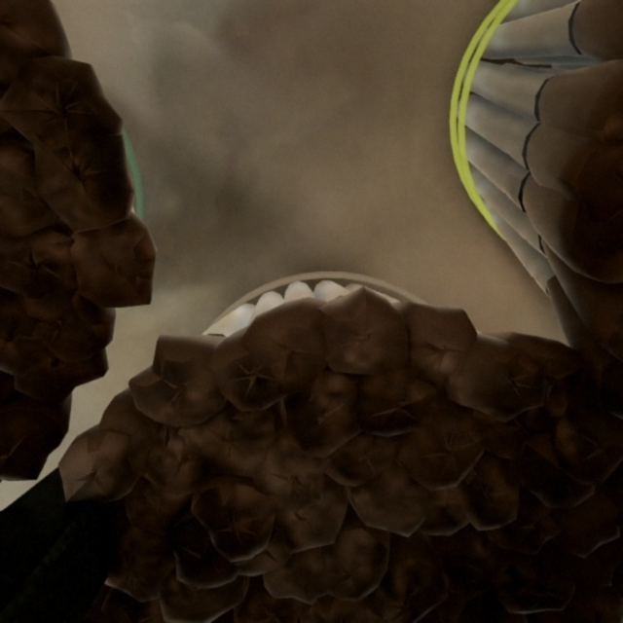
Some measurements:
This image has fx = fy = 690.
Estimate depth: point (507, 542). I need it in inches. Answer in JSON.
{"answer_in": 2.7}

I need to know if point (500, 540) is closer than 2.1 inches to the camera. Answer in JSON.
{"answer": false}

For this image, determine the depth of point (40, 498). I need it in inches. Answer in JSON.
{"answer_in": 2.7}

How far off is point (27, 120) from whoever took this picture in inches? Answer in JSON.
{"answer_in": 2.2}

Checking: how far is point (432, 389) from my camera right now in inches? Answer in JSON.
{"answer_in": 2.5}

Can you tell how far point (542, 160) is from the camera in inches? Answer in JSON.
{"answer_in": 2.4}

